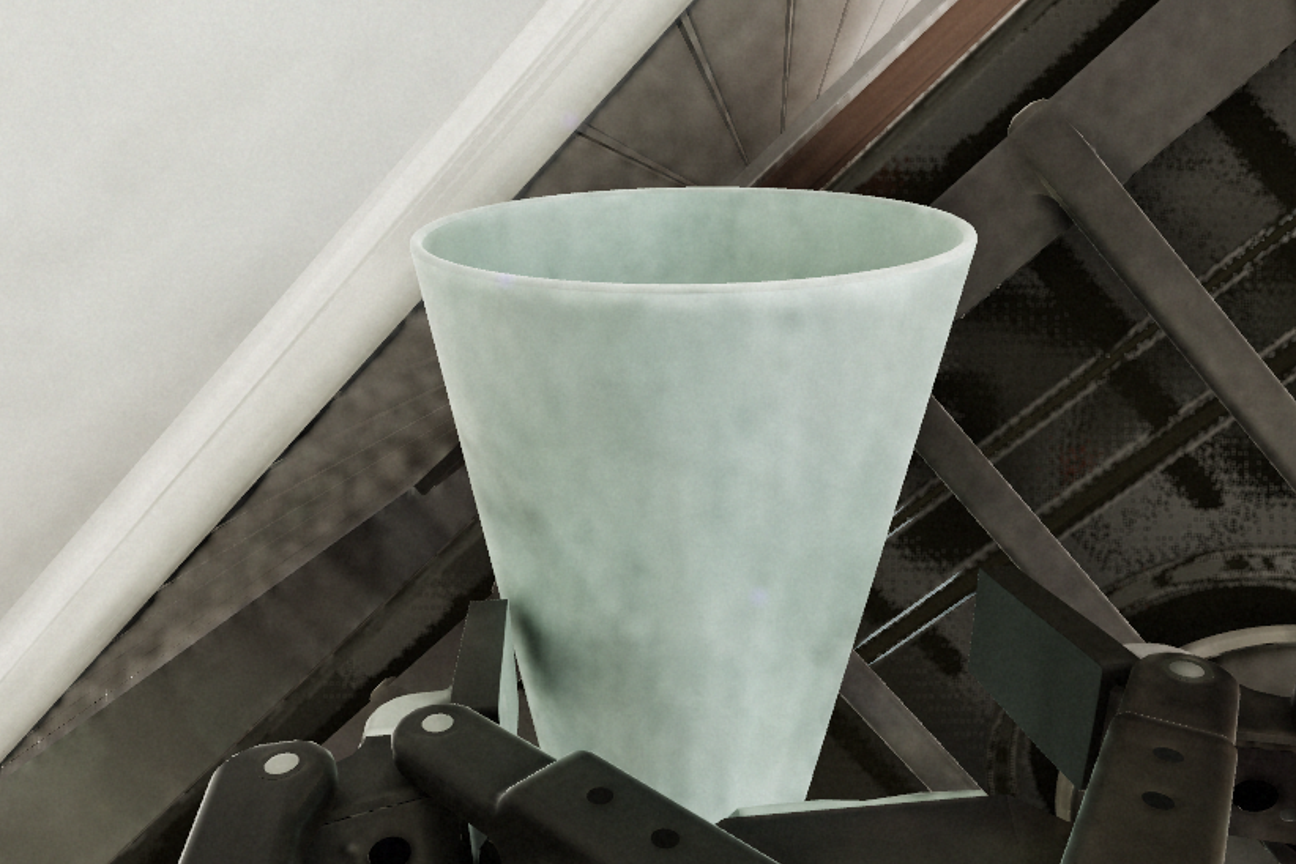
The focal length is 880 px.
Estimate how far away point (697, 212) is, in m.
0.183
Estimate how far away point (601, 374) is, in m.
0.113
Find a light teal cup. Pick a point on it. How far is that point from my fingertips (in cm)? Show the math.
Where the fingertips would meet: at (731, 603), depth ~ 17.3 cm
Light teal cup: at (738, 563), depth ~ 12.9 cm
Forward = object depth - fingertip depth = 12.9 - 17.3 = -4.4 cm
Right of the fingertips ~ -0.5 cm
Down from the fingertips ~ -1.0 cm
Distance = sqrt(forward**2 + right**2 + down**2) = sqrt((-4.4)**2 + (-0.5)**2 + (-1.0)**2) = 4.5 cm
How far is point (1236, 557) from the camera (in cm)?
24.6
